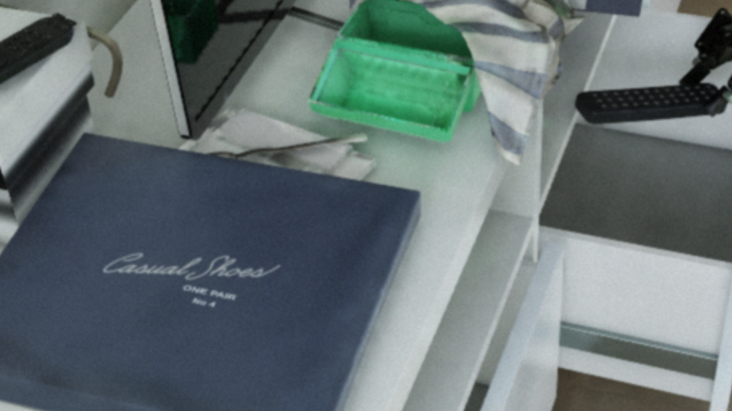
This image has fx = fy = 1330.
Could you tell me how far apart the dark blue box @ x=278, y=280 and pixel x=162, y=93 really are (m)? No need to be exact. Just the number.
0.3

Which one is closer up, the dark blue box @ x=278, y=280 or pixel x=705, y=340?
dark blue box @ x=278, y=280

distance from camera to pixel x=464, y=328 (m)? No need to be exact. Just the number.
1.3

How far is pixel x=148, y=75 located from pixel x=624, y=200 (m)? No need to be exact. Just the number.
0.8

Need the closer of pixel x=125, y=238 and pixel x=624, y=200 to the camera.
pixel x=125, y=238

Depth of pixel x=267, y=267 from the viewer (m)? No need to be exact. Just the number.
1.1

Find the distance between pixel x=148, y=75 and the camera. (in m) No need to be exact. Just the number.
1.3

